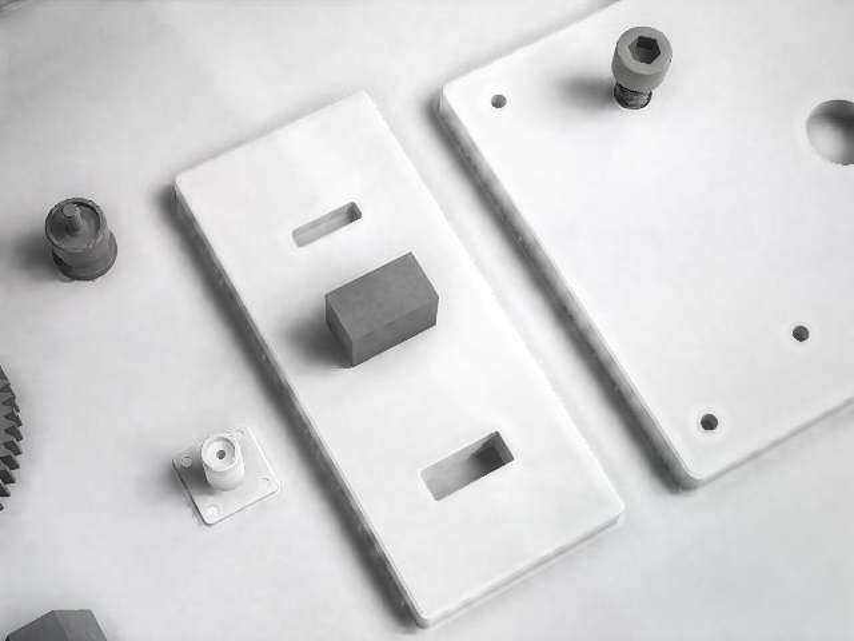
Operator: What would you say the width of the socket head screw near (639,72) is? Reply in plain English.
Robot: To fit around the socket head screw near (639,72), the fingers should spread 1.3 cm.
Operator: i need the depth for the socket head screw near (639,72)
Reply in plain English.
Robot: The camera is separated from the socket head screw near (639,72) by 36.7 cm.
